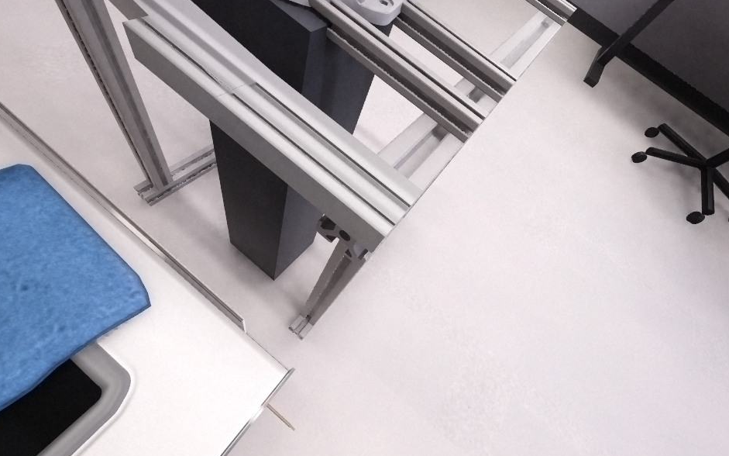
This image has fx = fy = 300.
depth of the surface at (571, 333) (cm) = 89.9
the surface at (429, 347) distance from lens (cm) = 74.3
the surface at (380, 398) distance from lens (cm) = 65.5
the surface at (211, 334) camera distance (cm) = 15.5
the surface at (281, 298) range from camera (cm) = 69.1
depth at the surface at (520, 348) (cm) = 82.1
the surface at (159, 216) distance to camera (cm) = 69.4
